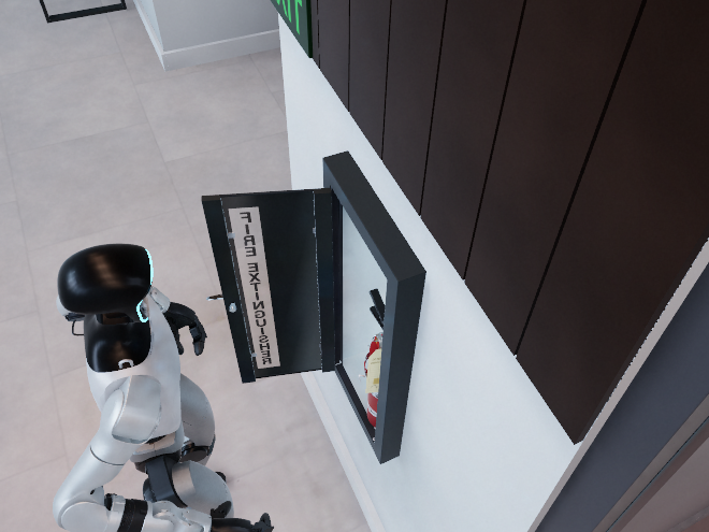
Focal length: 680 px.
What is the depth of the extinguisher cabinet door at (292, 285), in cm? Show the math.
Real size ≈ 21.7 cm
Edges: (221, 289), (332, 283)
Apparent size = √((332 − 221)² + (289 − 283)²) = 111 px
Depth = focal length × real size / apparent size = 680 × 21.7 / 111 = 132.9 cm
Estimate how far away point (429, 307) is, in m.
1.068
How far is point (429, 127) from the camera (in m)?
0.838
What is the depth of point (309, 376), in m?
2.271
